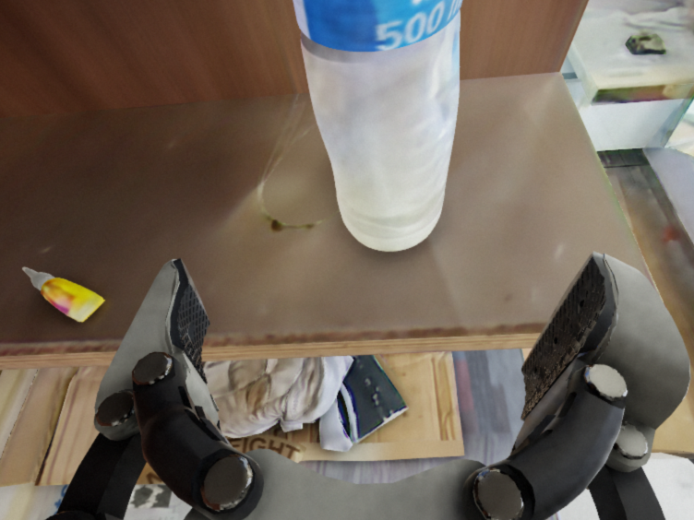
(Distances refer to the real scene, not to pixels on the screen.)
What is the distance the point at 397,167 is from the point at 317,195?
0.309 feet

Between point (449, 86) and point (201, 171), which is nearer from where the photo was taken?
point (449, 86)

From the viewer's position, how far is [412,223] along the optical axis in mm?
178

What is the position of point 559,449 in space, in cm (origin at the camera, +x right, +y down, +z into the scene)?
(3.7, 3.2, 6.1)

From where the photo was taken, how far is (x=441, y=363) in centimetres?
39.4

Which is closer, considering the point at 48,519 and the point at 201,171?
the point at 48,519

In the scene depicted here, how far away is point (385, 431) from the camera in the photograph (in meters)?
0.37

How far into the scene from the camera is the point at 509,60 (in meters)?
0.25

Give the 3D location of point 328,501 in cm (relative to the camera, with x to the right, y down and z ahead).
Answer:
(-0.3, 4.2, 6.4)

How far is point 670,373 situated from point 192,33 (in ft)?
0.99

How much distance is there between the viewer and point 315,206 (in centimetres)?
23.1

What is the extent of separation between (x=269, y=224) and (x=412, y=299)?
0.10 metres

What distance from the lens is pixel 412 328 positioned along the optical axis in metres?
0.18

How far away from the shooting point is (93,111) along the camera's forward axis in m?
0.31

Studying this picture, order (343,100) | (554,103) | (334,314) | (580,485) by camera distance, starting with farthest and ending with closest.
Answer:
(554,103) → (334,314) → (343,100) → (580,485)

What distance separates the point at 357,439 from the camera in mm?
359

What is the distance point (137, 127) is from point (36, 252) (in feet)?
0.37
